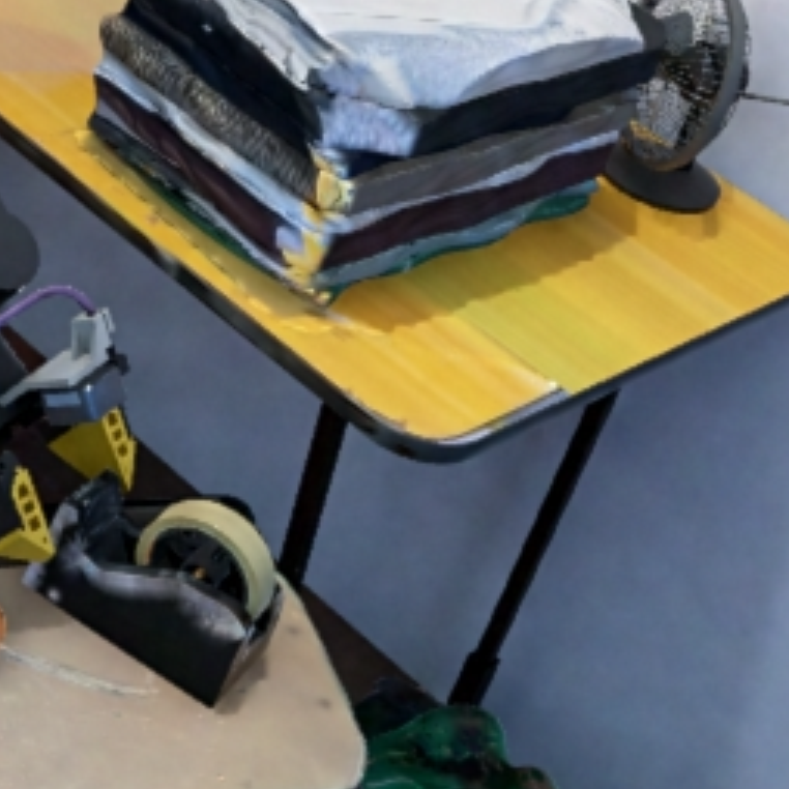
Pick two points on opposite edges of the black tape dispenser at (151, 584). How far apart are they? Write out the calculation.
Actual span ≈ 16.5 cm
Edge pixels: (54, 519), (260, 657)
Span in pixels = √((260 − 54)² + (657 − 519)²) = 248 px
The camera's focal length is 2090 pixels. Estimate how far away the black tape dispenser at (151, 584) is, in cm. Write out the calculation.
Distance from the camera = focal length × actual span ÷ span in pixels = 2090 × 16.5 ÷ 248 = 139.1 cm
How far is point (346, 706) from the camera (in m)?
1.394
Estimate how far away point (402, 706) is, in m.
1.840
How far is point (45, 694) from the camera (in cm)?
133.4
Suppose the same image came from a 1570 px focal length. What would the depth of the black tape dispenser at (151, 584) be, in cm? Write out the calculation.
Distance from the camera = focal length × actual span ÷ span in pixels = 1570 × 16.5 ÷ 248 = 104.5 cm
